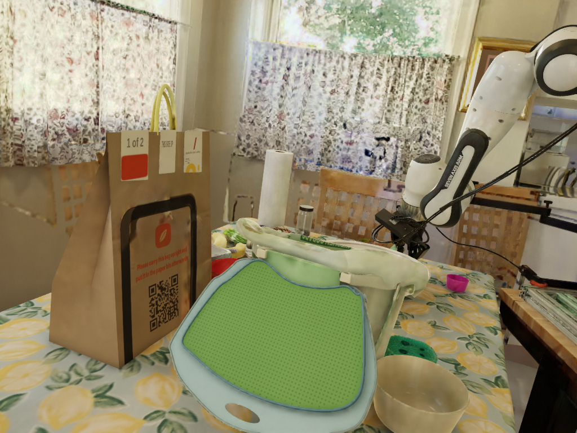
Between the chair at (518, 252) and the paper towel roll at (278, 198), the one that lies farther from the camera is the chair.
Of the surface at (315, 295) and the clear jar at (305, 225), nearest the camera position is the surface at (315, 295).
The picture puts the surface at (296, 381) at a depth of 55.1 cm.
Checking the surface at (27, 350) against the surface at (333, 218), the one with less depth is the surface at (27, 350).
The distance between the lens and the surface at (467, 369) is 84.6 cm.
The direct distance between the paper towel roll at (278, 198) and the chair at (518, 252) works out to 138.0 cm.
